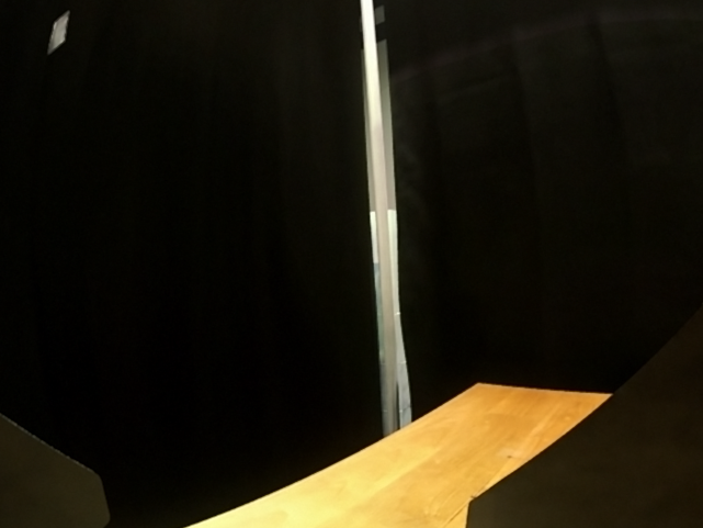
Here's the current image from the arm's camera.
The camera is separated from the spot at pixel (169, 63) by 54.2 centimetres.
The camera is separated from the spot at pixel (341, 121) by 77.1 centimetres.
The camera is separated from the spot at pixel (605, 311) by 57.8 centimetres.
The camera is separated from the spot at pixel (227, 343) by 61.1 centimetres.
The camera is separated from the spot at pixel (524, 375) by 63.3 centimetres.
